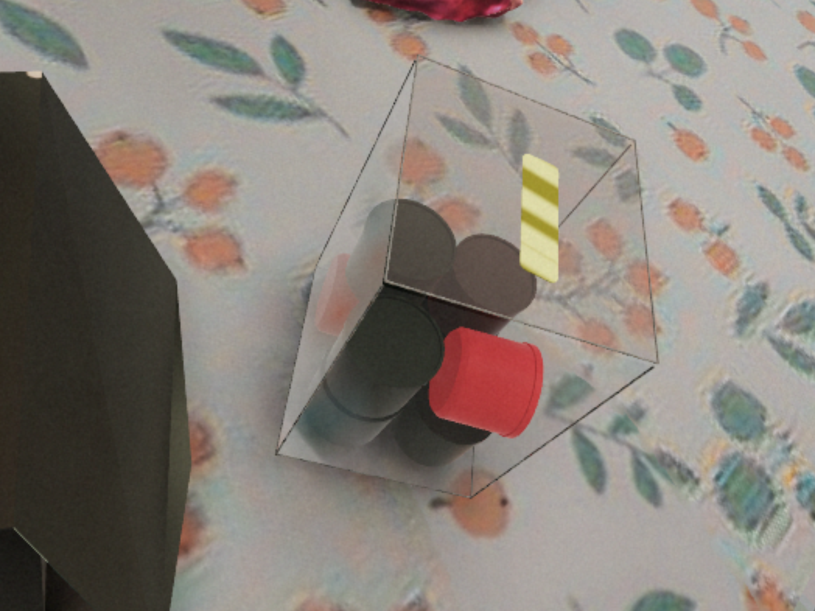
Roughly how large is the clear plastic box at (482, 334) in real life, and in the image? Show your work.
Physical size ~ 13.4 cm
Edge pixels: (447, 492), (535, 101)
Apparent size = sqrt((535 - 447)**2 + (492 - 101)**2) = 401 px
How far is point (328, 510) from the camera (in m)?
0.25
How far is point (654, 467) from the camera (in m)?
0.31
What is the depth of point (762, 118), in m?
0.50
